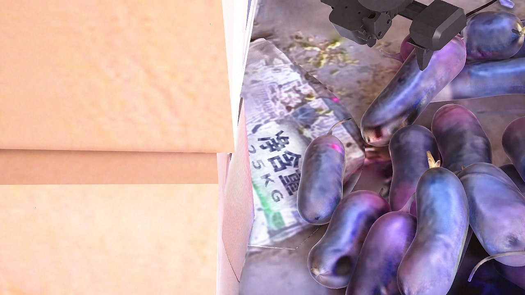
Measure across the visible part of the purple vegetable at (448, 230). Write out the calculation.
Physical size: about 5.5 cm
Endpoints: (417, 223), (467, 234)
Size in the image = sqrt((467 - 417)^2 + (234 - 223)^2) = 51 px
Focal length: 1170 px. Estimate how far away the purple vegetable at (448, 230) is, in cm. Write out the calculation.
Depth = focal length * physical size / size in the image = 1170 * 5.5 / 51 = 126.2 cm
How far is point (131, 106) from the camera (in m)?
0.912
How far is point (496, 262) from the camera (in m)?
1.307
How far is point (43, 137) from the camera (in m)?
0.941
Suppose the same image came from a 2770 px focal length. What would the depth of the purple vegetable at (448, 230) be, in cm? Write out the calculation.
Depth = focal length * physical size / size in the image = 2770 * 5.5 / 51 = 298.7 cm
